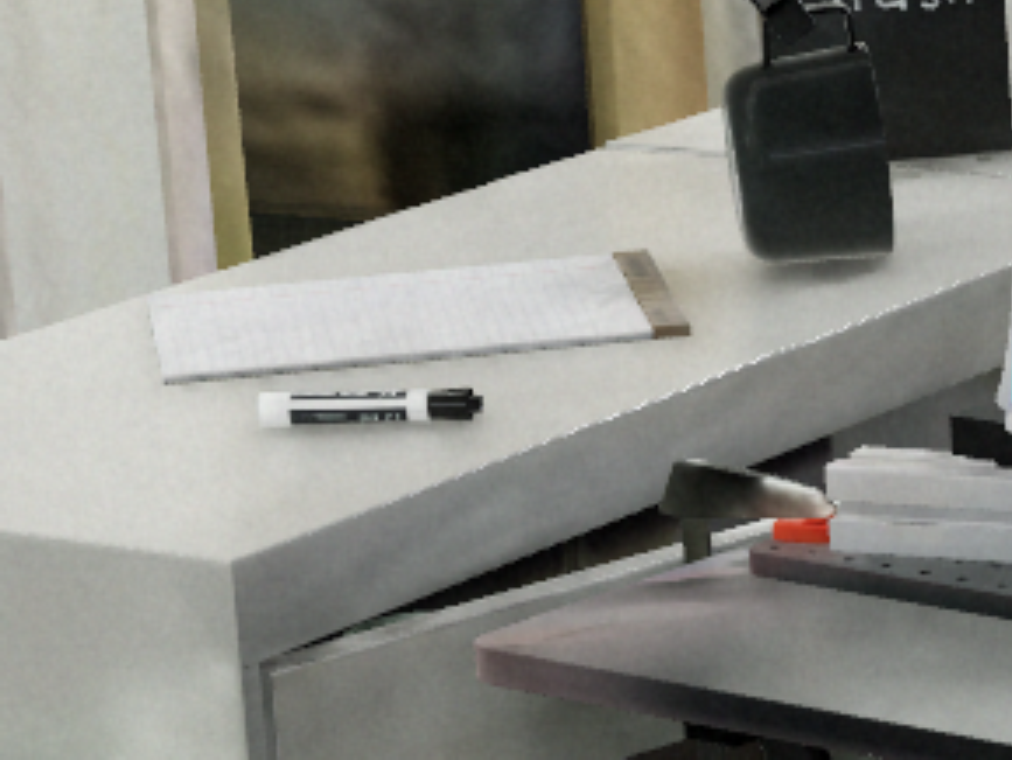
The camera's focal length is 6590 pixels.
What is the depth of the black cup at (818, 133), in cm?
387.9
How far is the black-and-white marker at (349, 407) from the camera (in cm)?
362.3
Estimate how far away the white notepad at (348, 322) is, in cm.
378.4
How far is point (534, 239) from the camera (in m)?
4.01
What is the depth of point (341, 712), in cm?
335.2
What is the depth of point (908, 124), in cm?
415.0
